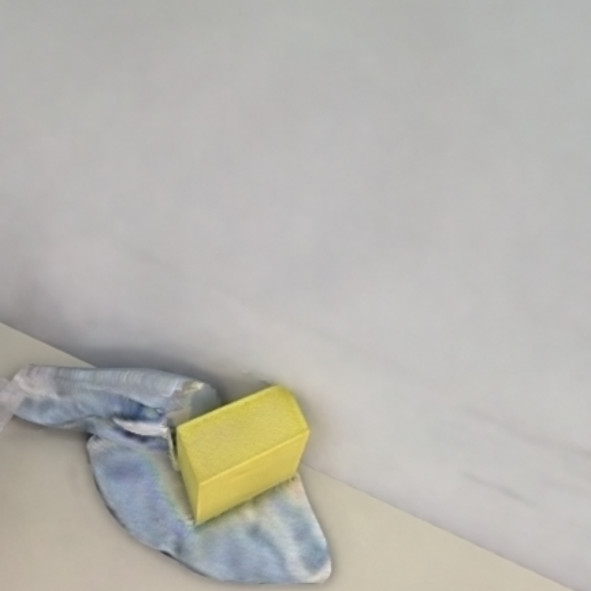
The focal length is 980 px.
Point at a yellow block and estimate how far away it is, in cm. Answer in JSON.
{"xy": [270, 431], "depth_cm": 80.1}
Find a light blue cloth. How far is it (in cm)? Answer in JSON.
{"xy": [142, 409], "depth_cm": 81.9}
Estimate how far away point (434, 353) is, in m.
0.720
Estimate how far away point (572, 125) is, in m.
0.532
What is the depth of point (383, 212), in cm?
63.3
